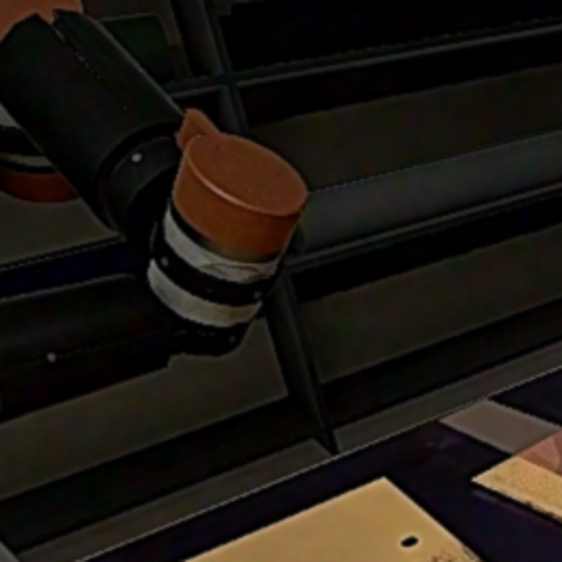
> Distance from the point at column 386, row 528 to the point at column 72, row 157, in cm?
35.9 centimeters
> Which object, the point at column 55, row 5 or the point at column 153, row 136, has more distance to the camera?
The point at column 55, row 5
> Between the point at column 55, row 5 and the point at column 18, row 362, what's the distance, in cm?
37.0 centimeters
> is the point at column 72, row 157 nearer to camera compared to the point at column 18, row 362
No
